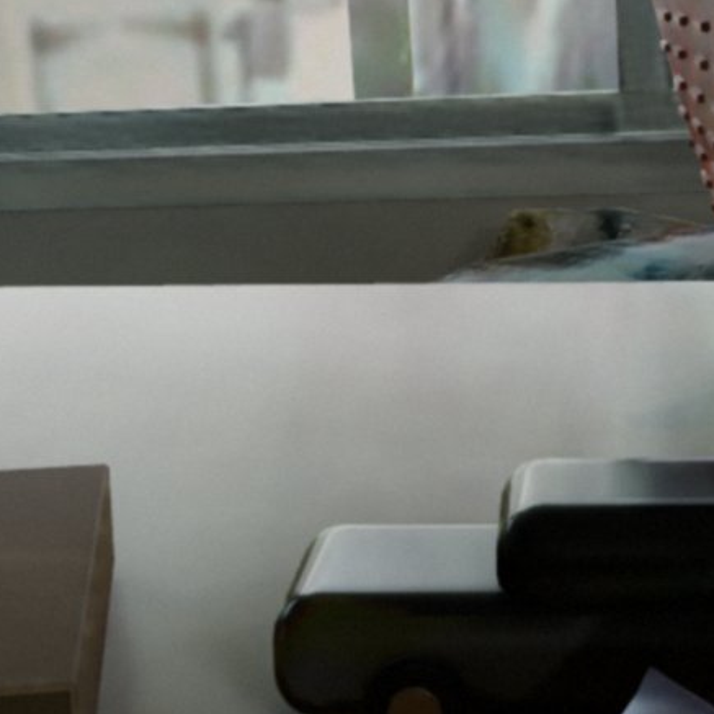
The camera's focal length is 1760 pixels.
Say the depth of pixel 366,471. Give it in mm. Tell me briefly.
282mm, roughly.
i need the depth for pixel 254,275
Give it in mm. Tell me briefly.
Maybe 1798mm.
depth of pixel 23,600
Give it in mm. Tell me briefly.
It's roughly 187mm from the lens.
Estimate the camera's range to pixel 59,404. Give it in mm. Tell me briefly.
Roughly 332mm from the viewpoint.
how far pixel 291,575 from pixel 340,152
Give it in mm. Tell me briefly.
My estimate is 1518mm.
